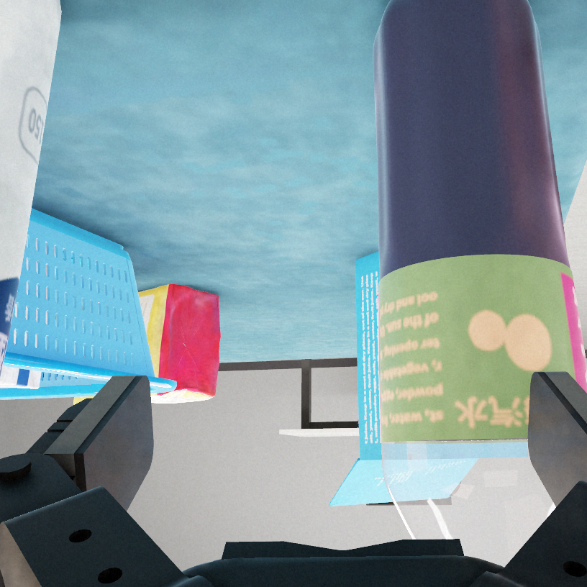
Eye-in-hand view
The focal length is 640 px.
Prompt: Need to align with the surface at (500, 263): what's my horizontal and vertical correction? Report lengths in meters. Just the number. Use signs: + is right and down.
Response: 0.044, -0.026

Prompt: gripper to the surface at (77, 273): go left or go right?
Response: left

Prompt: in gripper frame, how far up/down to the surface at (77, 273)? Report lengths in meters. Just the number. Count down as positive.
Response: 0.037

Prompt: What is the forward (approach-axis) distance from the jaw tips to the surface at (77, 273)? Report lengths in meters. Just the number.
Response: 0.290

